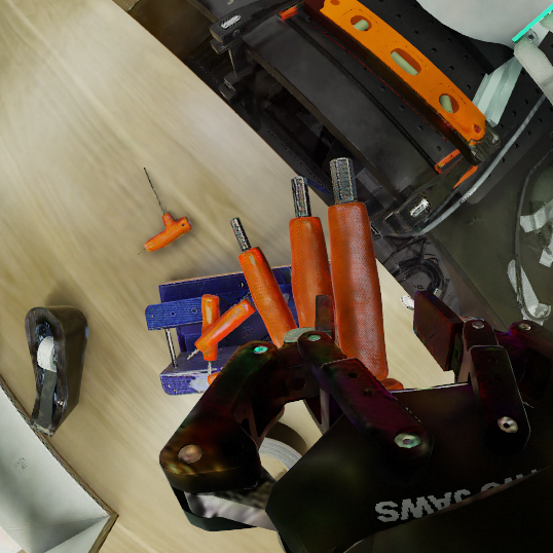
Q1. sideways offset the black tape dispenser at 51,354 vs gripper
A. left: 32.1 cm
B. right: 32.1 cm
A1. A

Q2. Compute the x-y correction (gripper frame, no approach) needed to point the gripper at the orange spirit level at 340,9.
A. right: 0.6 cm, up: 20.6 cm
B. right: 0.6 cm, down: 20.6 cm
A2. A

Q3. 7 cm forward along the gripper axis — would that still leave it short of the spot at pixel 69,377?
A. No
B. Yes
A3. B

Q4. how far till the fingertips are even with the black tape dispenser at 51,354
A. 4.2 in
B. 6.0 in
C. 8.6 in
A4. B

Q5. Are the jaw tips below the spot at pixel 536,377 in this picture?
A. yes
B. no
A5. B

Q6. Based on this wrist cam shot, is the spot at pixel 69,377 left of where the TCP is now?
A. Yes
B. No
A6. A

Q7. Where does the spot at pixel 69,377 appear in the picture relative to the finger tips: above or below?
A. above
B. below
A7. B

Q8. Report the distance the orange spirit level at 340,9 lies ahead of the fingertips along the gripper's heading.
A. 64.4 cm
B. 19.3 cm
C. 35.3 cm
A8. B

